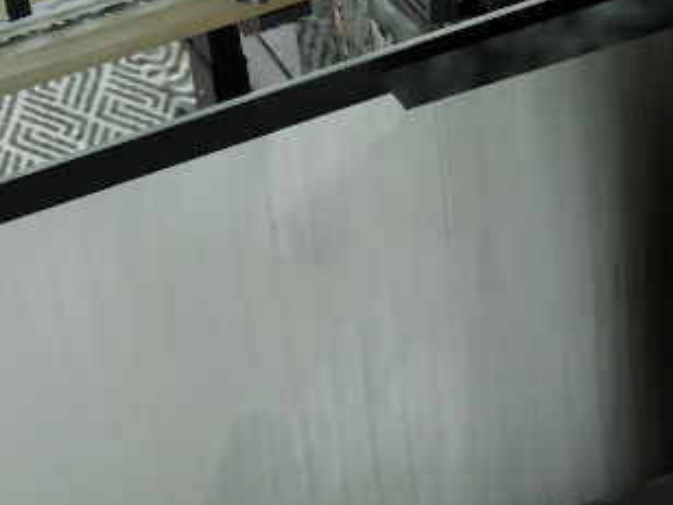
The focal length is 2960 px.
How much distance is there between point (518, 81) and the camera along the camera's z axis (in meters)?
3.44

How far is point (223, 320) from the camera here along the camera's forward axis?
11.335 ft

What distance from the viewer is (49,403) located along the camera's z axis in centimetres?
342.1

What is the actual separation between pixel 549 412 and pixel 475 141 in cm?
43.9

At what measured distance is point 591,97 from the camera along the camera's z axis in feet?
11.45

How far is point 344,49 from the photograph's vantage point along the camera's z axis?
388.8cm

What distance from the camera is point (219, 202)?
3.36 meters

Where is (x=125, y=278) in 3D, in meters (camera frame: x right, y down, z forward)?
(-0.240, 0.030, 3.370)

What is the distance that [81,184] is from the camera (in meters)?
3.25

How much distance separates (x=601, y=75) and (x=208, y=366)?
0.57 metres

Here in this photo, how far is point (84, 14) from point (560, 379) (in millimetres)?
747

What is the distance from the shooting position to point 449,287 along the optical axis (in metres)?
3.56

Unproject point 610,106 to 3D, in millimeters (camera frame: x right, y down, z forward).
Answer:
(323, -173, 3507)

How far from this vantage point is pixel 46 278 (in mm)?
3328

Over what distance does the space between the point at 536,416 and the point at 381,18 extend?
21.05 inches

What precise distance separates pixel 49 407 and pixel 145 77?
67.89 inches

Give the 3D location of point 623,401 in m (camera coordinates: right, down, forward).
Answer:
(0.363, 0.188, 3.765)
